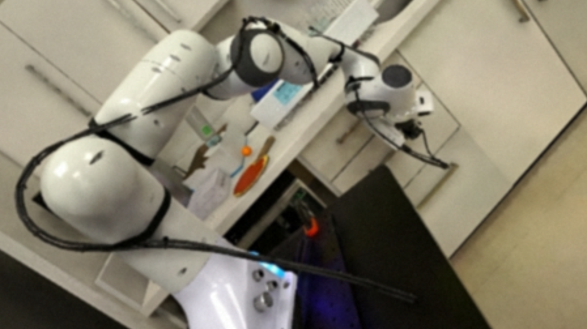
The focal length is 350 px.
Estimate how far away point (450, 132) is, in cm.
121.4
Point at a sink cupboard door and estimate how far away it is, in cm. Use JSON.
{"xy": [527, 86], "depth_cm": 125.4}
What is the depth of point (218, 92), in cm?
66.8
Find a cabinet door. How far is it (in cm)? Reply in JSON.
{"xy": [17, 111], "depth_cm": 115.9}
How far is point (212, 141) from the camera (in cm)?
143.0
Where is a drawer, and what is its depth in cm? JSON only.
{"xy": [337, 136], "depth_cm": 112.6}
